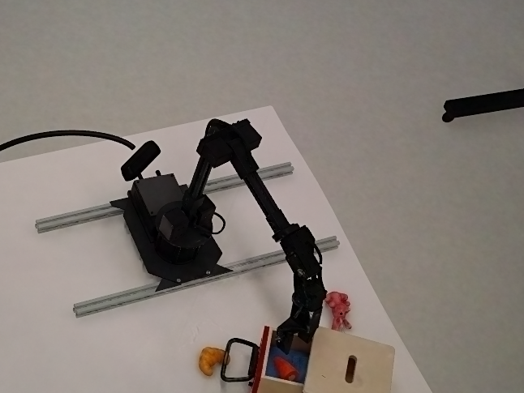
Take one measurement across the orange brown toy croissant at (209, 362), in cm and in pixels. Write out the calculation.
Physical size ≈ 5.6 cm
Edge pixels: (206, 375), (214, 347)
Size in pixels = sqrt((214 - 206)^2 + (375 - 347)^2) = 29 px
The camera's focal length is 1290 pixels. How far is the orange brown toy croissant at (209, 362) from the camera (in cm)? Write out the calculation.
Depth = focal length * physical size / size in pixels = 1290 * 5.6 / 29 = 249.1 cm
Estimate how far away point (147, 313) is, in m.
2.462
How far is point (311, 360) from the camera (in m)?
2.332
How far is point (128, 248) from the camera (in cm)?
255.5
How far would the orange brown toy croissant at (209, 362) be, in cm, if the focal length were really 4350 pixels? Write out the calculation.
Depth = focal length * physical size / size in pixels = 4350 * 5.6 / 29 = 840.0 cm
